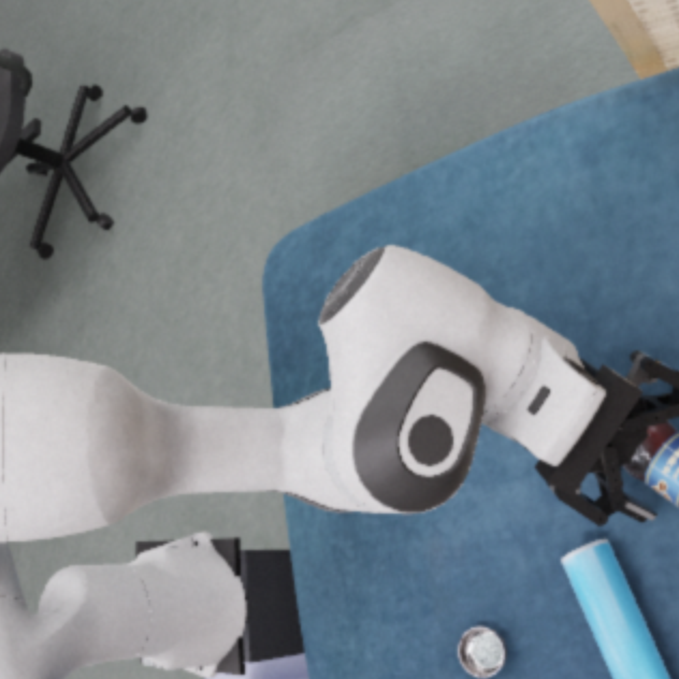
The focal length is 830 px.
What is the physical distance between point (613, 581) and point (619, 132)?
45.0cm

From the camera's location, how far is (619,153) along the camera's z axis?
0.791 m

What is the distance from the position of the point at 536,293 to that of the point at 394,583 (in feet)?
1.114

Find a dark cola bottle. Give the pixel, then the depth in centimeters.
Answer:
(658,463), 64.6 centimeters

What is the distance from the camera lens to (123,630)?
84.5cm

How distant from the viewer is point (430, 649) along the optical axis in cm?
80.6

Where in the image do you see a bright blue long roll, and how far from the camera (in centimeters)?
[645,675], 62.3 centimeters

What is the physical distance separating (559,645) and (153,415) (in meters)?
0.449

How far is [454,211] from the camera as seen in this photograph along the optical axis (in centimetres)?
90.0

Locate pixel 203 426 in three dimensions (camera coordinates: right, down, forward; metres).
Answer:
(-0.098, 0.060, 0.584)

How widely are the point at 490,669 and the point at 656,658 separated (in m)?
0.184

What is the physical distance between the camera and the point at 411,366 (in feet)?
1.724

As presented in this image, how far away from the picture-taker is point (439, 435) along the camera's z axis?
0.519 meters

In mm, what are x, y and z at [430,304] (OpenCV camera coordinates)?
(60, -23, 543)

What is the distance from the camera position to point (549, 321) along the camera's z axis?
0.801 meters

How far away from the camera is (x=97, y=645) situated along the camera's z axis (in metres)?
0.817
